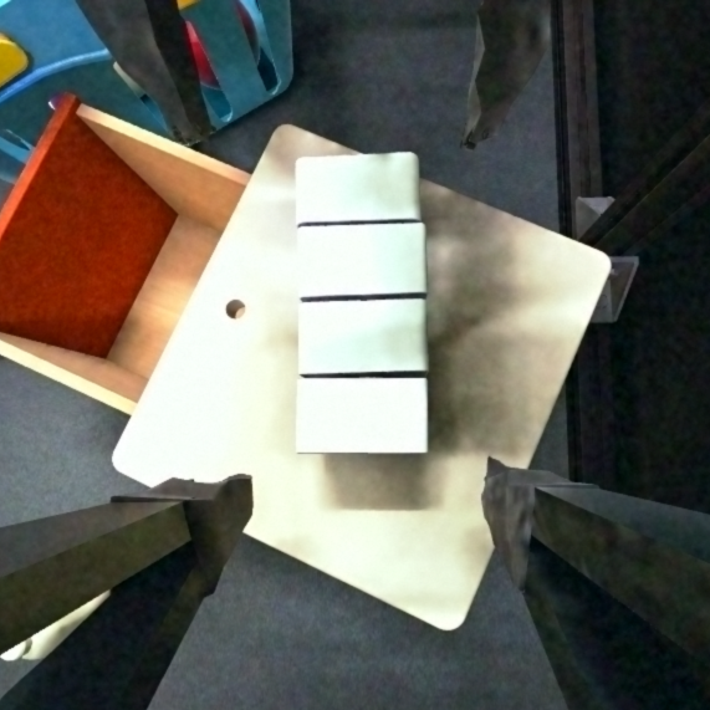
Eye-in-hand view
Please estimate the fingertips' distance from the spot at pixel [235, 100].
About 26.8 cm

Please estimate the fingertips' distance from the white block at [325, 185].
About 8.5 cm

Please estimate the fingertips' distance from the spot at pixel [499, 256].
About 10.0 cm

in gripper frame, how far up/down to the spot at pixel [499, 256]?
5.6 cm up

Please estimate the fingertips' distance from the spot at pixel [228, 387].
About 7.4 cm

